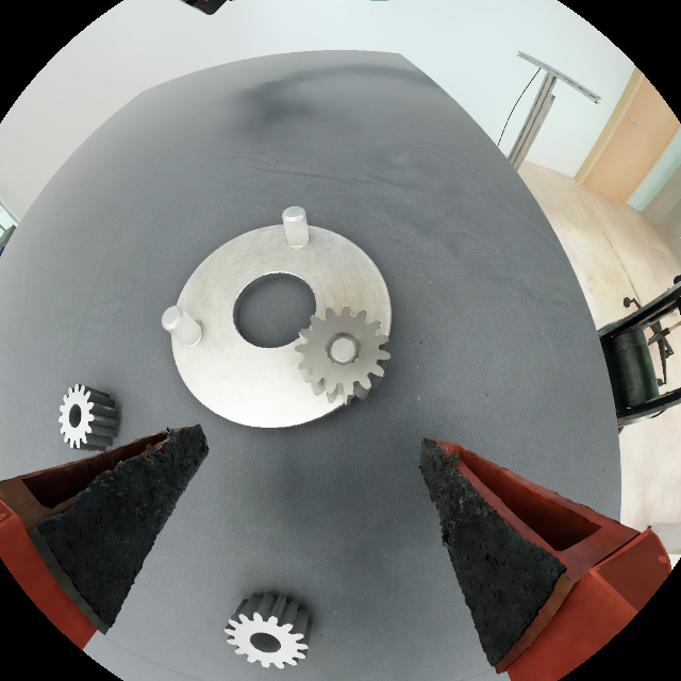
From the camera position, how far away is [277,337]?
0.16m

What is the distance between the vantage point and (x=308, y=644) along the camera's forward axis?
0.07m

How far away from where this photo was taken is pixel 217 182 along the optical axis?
0.22 m

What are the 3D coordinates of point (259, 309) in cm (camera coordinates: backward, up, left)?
(-16.7, 2.0, 5.1)

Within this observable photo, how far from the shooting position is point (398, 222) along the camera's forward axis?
19.6cm

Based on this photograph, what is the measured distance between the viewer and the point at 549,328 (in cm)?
16.4

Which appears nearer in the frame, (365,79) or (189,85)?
(365,79)

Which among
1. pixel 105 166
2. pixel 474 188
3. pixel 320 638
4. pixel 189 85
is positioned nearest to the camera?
pixel 320 638

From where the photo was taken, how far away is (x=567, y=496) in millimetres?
119

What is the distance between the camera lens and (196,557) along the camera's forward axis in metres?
0.11

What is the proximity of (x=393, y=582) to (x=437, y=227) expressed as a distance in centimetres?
24.0

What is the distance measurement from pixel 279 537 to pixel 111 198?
1.290 ft

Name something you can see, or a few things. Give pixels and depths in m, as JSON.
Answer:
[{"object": "silver carrier plate", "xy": [209, 295], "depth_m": 0.162}, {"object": "silver gear", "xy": [253, 621], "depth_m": 0.078}]

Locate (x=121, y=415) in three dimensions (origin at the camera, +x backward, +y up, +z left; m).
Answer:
(-0.139, -0.049, 0.144)

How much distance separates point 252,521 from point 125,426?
103 mm

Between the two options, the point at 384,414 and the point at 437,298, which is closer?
the point at 384,414

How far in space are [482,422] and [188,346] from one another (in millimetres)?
177

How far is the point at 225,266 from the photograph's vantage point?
171 mm
